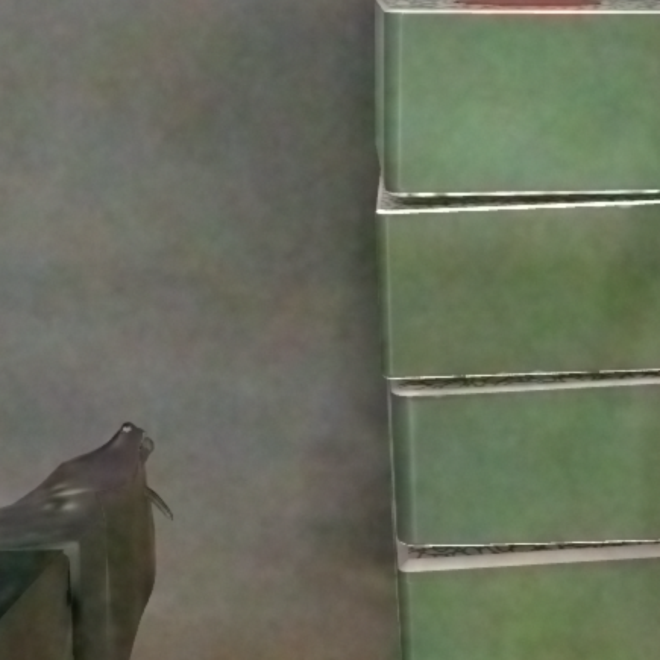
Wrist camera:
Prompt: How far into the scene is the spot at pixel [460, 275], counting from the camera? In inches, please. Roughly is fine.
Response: 7 inches

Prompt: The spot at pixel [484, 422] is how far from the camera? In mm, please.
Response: 174 millimetres

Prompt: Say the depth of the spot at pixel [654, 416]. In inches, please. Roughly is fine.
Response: 7 inches

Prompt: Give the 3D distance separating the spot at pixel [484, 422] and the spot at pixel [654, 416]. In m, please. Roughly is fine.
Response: 0.02 metres

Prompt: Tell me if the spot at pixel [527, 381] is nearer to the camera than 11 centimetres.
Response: no

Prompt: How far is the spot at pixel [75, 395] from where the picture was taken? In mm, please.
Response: 214 millimetres

